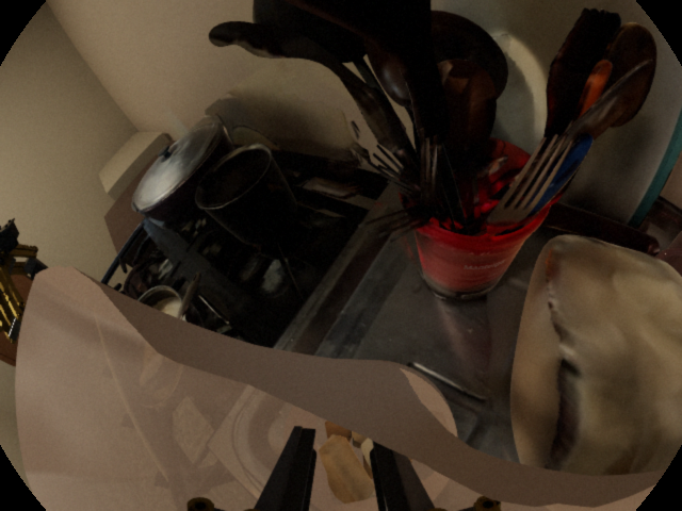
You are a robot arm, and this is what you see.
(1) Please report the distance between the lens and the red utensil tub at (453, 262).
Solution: About 180 millimeters.
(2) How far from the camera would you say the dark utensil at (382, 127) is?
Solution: About 144 millimeters.
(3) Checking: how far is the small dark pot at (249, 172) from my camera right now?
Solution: About 487 millimeters.
